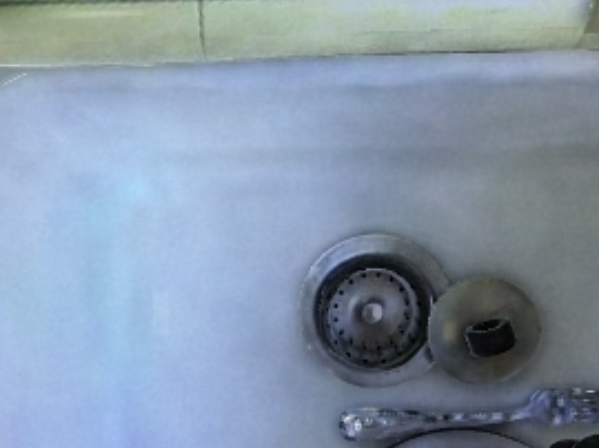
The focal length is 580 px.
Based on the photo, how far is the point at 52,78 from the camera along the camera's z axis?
0.870 ft

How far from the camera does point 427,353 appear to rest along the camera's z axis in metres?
0.439

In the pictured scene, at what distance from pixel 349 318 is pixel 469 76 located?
22.7cm

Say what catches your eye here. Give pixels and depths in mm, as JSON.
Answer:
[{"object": "drain basket", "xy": [391, 313], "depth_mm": 452}, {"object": "metal lid", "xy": [502, 329], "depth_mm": 384}, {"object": "silver utensil", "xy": [360, 426], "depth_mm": 430}]

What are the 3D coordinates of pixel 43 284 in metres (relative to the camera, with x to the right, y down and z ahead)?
(-0.153, 0.037, 0.326)

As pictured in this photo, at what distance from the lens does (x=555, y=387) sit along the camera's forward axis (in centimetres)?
43.6

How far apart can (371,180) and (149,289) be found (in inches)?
7.12

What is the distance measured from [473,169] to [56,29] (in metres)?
0.289

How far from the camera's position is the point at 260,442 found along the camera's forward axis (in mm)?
431

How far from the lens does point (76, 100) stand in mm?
285

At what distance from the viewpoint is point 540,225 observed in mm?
436

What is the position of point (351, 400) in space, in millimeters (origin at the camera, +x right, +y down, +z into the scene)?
(37, 136, 436)

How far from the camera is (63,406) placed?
1.130ft

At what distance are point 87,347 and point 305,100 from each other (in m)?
0.222

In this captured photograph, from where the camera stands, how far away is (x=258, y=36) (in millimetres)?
252
